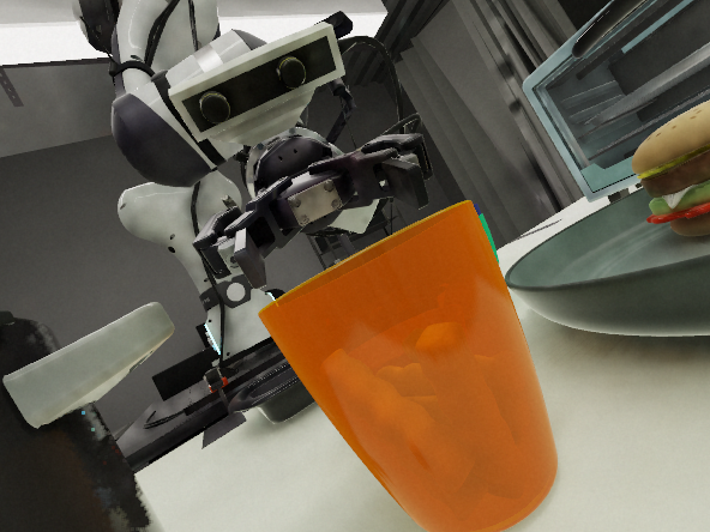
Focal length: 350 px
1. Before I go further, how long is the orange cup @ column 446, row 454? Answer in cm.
Maybe 7.9 cm.
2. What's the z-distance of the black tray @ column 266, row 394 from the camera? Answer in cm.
28.5 cm or so.
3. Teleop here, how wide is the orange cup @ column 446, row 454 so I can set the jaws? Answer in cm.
Something like 5.7 cm.
